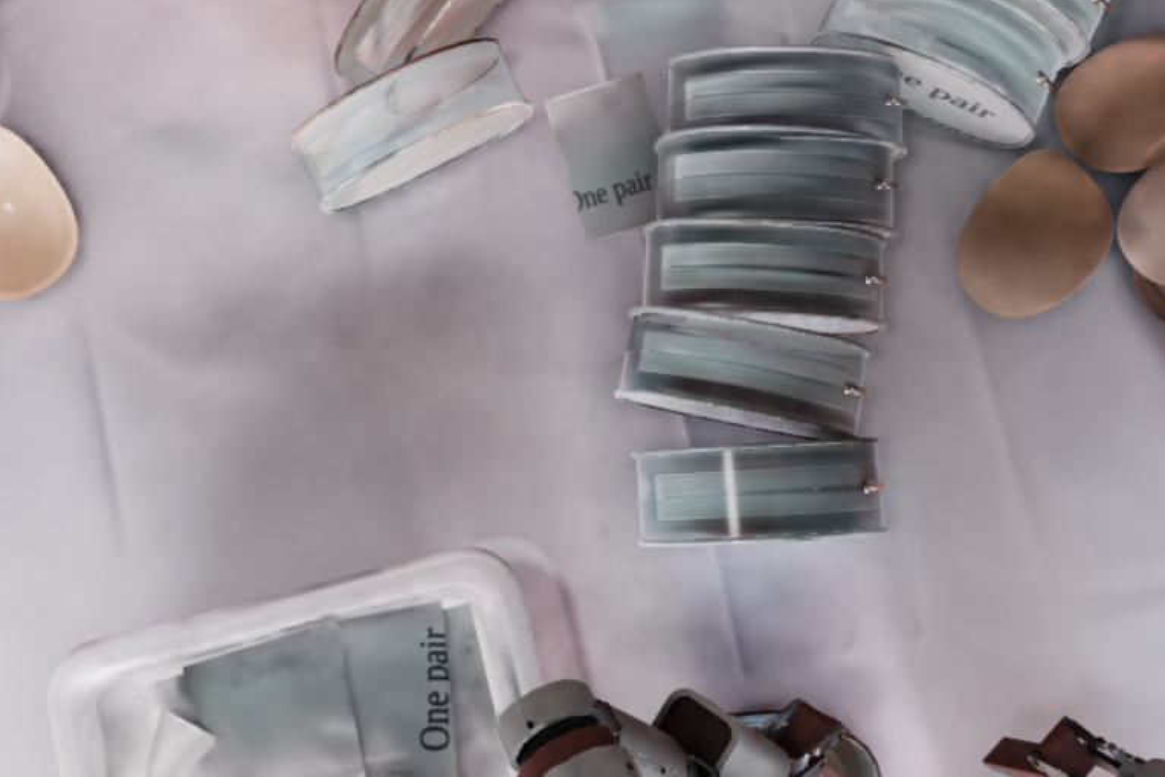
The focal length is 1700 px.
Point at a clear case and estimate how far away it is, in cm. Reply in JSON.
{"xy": [715, 510], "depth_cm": 107.8}
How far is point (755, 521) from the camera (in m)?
1.07
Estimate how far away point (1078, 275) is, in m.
1.17
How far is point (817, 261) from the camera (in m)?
1.10
